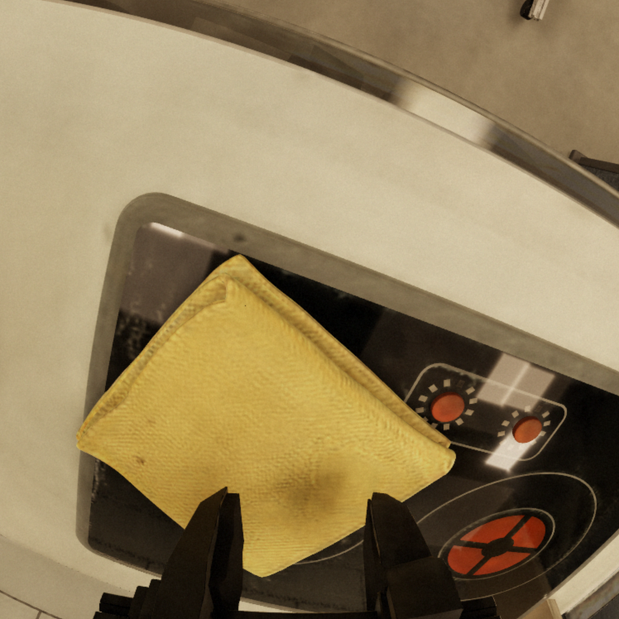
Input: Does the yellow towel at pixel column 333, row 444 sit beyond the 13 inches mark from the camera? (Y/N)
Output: N
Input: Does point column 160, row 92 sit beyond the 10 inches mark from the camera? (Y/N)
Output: N
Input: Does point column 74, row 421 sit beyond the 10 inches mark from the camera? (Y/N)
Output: N
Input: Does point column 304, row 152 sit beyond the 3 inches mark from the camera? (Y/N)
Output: Y
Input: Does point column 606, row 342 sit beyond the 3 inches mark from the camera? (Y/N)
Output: Y
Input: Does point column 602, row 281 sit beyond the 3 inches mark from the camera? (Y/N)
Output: Y
